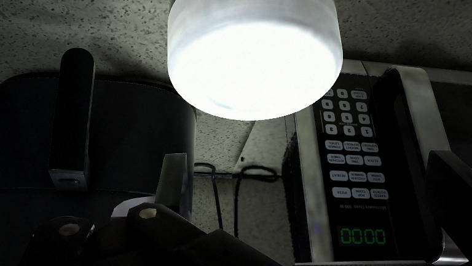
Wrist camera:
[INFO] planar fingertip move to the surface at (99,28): 15.8 centimeters left and 0.1 centimeters up
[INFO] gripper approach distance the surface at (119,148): 30.2 centimeters
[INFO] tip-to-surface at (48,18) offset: 20.7 centimeters left, 1.3 centimeters up and 33.0 centimeters forward
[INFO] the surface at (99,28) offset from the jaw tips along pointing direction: 34.0 centimeters
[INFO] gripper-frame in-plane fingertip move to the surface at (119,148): 14.1 centimeters left and 12.3 centimeters down
